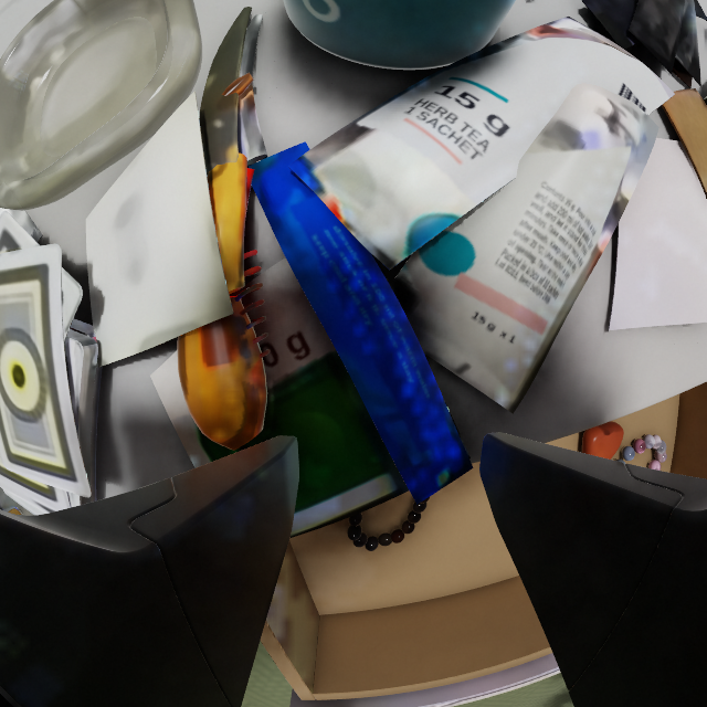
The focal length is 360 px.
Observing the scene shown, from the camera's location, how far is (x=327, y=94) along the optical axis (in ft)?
0.307

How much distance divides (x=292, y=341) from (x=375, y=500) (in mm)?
55

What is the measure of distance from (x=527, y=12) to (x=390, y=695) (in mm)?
428

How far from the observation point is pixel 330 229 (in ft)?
0.294

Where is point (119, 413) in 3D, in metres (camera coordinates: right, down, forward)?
(-0.086, 0.022, 0.111)

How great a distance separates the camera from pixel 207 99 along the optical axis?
0.085 m

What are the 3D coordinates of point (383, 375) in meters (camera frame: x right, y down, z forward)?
(0.008, 0.005, 0.089)

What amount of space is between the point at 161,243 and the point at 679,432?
0.434m

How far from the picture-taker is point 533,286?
0.088 meters

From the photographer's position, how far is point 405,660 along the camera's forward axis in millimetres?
220

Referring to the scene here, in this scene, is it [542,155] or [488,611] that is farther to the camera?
[488,611]

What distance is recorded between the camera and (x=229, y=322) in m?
0.090

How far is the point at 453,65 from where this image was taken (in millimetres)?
86

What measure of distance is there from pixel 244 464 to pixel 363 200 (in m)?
0.071

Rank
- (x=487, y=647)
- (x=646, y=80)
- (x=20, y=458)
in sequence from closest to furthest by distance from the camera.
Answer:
1. (x=646, y=80)
2. (x=20, y=458)
3. (x=487, y=647)

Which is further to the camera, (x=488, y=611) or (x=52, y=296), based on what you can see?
(x=488, y=611)

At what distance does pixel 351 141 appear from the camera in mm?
88

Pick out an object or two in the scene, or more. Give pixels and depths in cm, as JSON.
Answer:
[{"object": "white packaging", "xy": [500, 283], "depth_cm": 8.9}, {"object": "blue stick sachet", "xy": [423, 411], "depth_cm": 9.2}, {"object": "flat white sheet", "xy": [132, 302], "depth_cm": 9.1}]
